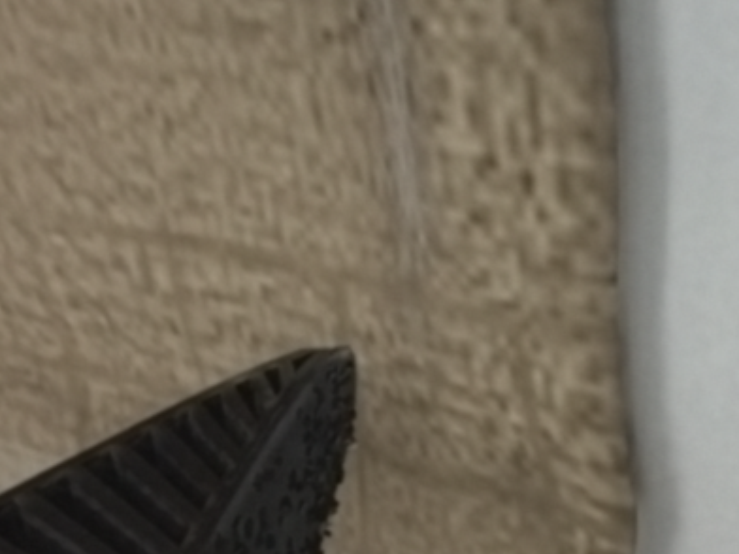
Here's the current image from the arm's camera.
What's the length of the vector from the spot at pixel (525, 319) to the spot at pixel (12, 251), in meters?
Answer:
They're about 0.091 m apart.
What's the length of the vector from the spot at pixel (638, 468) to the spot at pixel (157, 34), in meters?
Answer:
They're about 0.080 m apart.
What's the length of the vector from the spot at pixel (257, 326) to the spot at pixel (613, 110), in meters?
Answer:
They're about 0.071 m apart.
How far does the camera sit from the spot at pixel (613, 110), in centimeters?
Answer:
Close to 12.7 cm.
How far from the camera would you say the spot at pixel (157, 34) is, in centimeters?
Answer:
Looks like 16.1 cm.
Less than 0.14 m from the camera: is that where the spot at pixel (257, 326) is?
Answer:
No.
